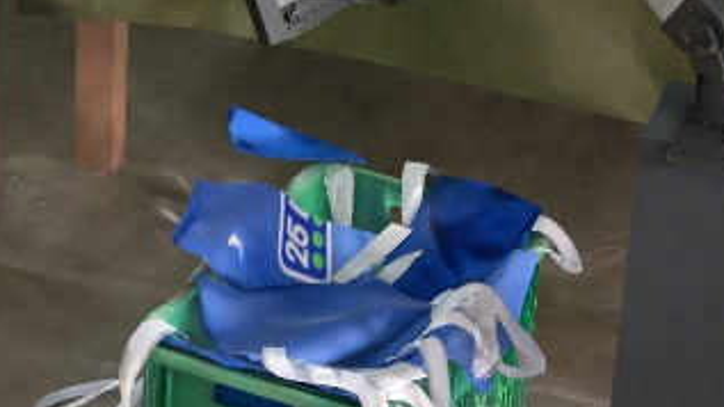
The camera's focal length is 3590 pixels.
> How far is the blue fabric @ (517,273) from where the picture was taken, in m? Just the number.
4.3
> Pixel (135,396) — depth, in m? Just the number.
4.3
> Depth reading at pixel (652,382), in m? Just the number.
3.9
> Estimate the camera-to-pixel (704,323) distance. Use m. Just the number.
3.8
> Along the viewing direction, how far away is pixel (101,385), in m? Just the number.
4.5
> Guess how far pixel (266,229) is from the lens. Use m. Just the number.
4.4
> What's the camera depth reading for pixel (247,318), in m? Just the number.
4.2
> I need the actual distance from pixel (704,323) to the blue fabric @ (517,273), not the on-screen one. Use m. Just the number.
0.5
